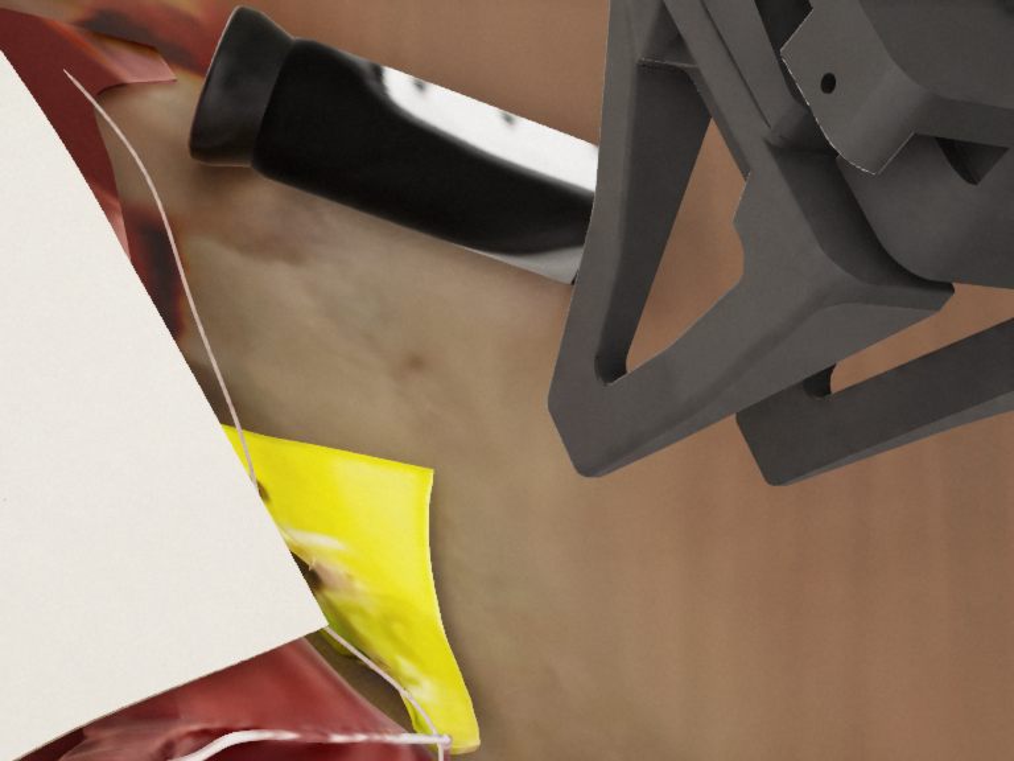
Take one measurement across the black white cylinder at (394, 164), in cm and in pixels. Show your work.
True size ≈ 2.5 cm
Opposite edges: (377, 217), (422, 80)
Size in the image = √((422 - 377)² + (217 - 80)²) = 144 px
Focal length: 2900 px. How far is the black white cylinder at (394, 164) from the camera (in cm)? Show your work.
Depth = focal length · true size / size in the image = 2900 · 2.5 / 144 = 50.3 cm
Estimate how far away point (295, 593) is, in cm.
40.8
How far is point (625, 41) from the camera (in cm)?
38.5
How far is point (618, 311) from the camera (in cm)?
40.4
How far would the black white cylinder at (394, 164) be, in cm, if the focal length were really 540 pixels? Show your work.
Depth = focal length · true size / size in the image = 540 · 2.5 / 144 = 9.4 cm
